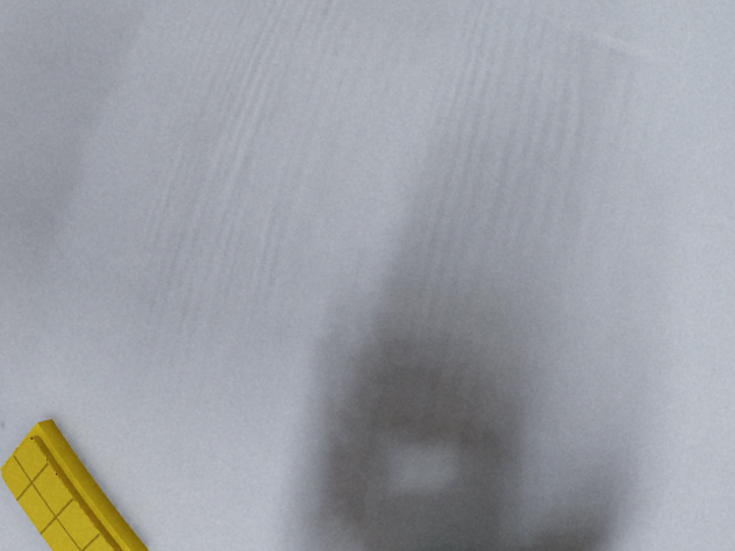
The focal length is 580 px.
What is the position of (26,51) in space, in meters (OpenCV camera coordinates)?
(-0.153, -0.103, 0.215)

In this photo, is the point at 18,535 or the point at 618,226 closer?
the point at 618,226

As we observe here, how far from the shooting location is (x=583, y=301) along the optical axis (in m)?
0.176

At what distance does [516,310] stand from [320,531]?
9.9 cm

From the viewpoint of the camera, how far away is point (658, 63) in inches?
7.05

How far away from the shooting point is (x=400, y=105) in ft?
0.621

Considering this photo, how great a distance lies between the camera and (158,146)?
200 millimetres

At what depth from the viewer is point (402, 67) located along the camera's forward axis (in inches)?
7.50

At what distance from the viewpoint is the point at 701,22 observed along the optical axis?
0.178 metres

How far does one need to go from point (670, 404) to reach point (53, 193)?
0.241 metres

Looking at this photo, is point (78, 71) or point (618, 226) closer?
point (618, 226)

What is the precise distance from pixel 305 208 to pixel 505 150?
69 mm

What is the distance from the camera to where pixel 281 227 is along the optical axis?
0.191 meters

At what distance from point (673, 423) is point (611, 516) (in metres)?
0.038

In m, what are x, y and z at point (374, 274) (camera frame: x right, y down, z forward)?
(0.002, 0.000, 0.185)

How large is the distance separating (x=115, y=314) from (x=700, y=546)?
0.746 ft

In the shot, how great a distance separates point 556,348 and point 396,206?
0.069 meters

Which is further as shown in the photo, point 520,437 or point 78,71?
point 78,71

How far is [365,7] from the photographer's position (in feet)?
0.638

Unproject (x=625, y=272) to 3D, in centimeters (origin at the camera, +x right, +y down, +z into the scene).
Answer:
(8.4, -0.2, 17.5)

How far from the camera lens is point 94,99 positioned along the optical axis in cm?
20.6
